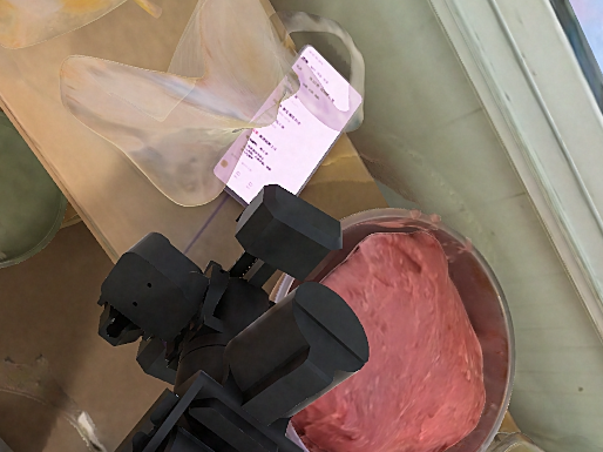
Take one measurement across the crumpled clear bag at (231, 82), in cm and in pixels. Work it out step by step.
True size ≈ 20.0 cm
Endpoints: (110, 142), (343, 27)
Size in pixels = √((343 − 110)² + (142 − 27)²) = 260 px
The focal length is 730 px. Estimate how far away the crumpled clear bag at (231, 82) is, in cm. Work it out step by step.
Distance from the camera = focal length × true size ÷ size in pixels = 730 × 20.0 ÷ 260 = 56.2 cm
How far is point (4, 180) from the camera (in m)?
0.88
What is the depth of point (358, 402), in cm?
58.5
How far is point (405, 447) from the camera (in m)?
0.66
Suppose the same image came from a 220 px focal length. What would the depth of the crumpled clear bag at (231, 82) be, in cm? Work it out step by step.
Distance from the camera = focal length × true size ÷ size in pixels = 220 × 20.0 ÷ 260 = 16.9 cm
